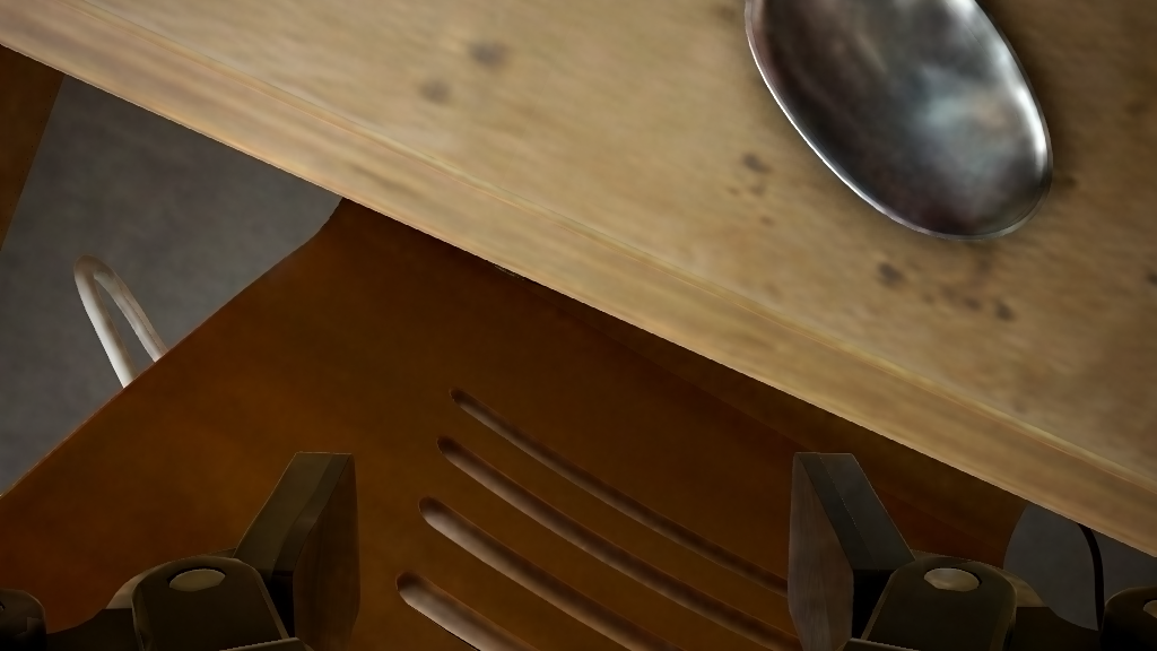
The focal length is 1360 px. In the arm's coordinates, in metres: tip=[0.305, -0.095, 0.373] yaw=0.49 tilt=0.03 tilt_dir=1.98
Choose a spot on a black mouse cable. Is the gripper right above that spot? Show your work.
Black mouse cable: pixel (1099, 614)
Going straight down, the gripper lands at: (574, 166)
Gap right in the image: about 0.184 m
Gap up in the image: about -0.141 m
Image right, in the arm's axes = (cos(yaw), sin(yaw)) = (cos(0.49), sin(0.49)) = (0.882, 0.471)
Image up, in the arm's axes = (-sin(yaw), cos(yaw)) = (-0.471, 0.882)
Move = gap right * image right + gap up * image up = 0.184 * (0.882, 0.471) + (-0.141) * (-0.471, 0.882) = (0.229, -0.038) m
New position = tip + move = (0.305, -0.095) + (0.229, -0.038) = (0.534, -0.133) m
Length of the move = sqrt(0.229^2 + (-0.038)^2) = 0.232 m
Lined up (within 0.02 m)? 0.232 >= 0.02, so no
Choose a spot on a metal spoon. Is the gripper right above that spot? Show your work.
Metal spoon: pixel (986, 163)
Going straight down, the gripper lands at: (574, 166)
Gap right in the image: about 0.074 m
Gap up in the image: about 0.037 m
Image right, in the arm's axes = (cos(yaw), sin(yaw)) = (cos(0.49), sin(0.49)) = (0.882, 0.471)
Image up, in the arm's axes = (-sin(yaw), cos(yaw)) = (-0.471, 0.882)
Move = gap right * image right + gap up * image up = 0.074 * (0.882, 0.471) + 0.037 * (-0.471, 0.882) = (0.048, 0.067) m
New position = tip + move = (0.305, -0.095) + (0.048, 0.067) = (0.353, -0.028) m
Length of the move = sqrt(0.048^2 + 0.067^2) = 0.082 m
Lined up (within 0.02 m)? 0.082 >= 0.02, so no
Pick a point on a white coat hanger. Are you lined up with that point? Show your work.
White coat hanger: pixel (88, 292)
Going straight down, the gripper lands at: (574, 166)
Gap right in the image: about -0.144 m
Gap up in the image: about -0.014 m
Image right, in the arm's axes = (cos(yaw), sin(yaw)) = (cos(0.49), sin(0.49)) = (0.882, 0.471)
Image up, in the arm's axes = (-sin(yaw), cos(yaw)) = (-0.471, 0.882)
Move = gap right * image right + gap up * image up = -0.144 * (0.882, 0.471) + (-0.014) * (-0.471, 0.882) = (-0.120, -0.080) m
New position = tip + move = (0.305, -0.095) + (-0.120, -0.080) = (0.185, -0.175) m
Length of the move = sqrt((-0.120)^2 + (-0.080)^2) = 0.144 m
Lined up (within 0.02 m)? 0.144 >= 0.02, so no
